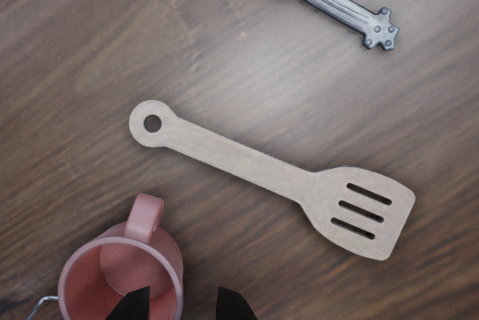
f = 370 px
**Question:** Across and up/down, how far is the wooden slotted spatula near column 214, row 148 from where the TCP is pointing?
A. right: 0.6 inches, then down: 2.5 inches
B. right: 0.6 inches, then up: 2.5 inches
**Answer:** B.

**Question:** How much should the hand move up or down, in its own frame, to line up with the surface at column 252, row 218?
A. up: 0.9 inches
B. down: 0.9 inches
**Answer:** A.

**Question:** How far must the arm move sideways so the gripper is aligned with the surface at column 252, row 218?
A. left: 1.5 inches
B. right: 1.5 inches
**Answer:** B.

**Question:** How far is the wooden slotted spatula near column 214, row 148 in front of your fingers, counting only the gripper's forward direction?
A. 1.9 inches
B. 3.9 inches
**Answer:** A.

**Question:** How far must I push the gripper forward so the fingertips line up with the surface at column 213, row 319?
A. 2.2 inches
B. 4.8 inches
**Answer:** A.

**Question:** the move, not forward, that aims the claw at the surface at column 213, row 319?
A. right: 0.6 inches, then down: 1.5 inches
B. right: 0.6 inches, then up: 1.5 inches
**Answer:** A.

